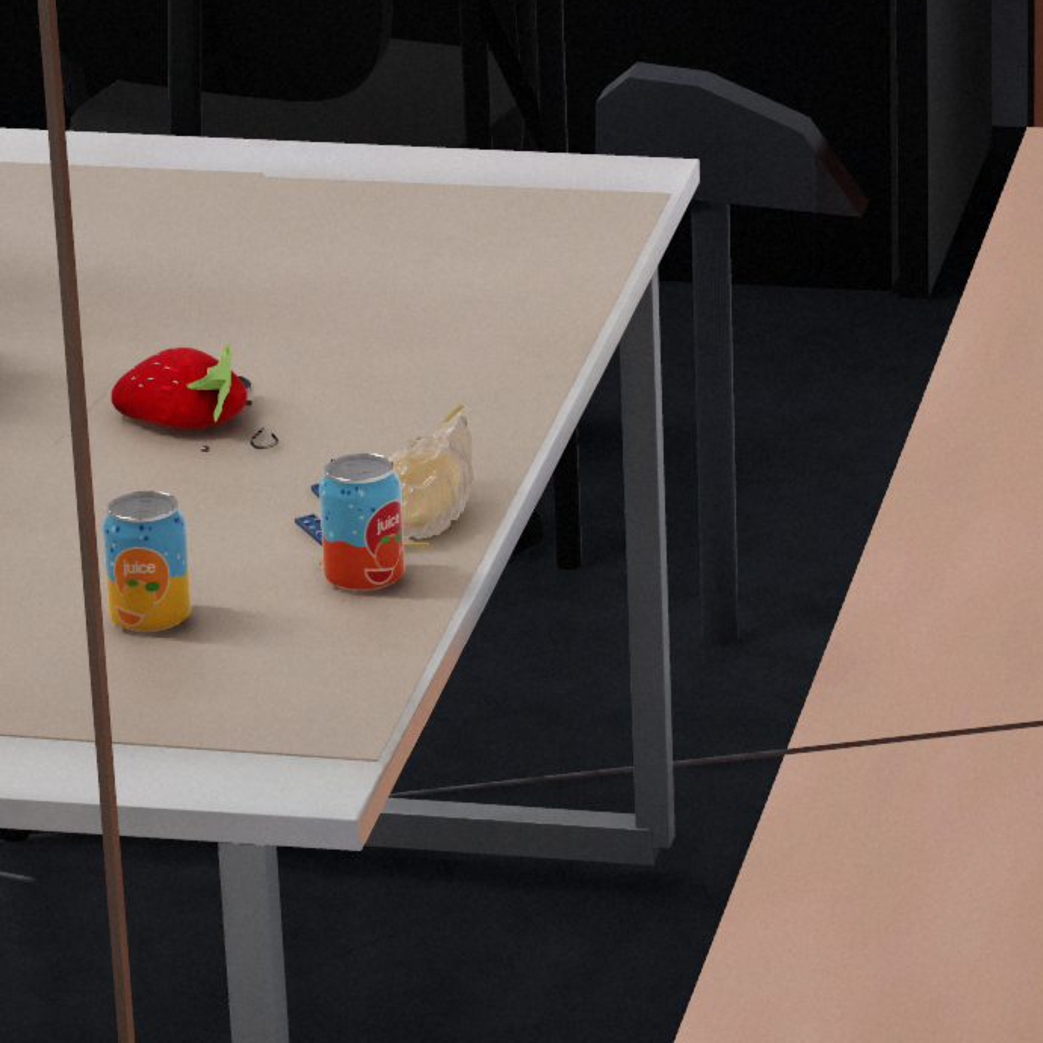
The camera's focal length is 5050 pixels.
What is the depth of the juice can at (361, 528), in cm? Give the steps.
Physical size ≈ 10.5 cm
Endpoints: (358, 453), (365, 590)
Size in pixels = √((365 - 358)² + (590 - 453)²) = 137 px
Distance from the camera = focal length × physical size / size in pixels = 5050 × 10.5 / 137 = 387.0 cm
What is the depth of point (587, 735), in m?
5.326
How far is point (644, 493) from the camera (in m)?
4.849
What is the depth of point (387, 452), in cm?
406.2
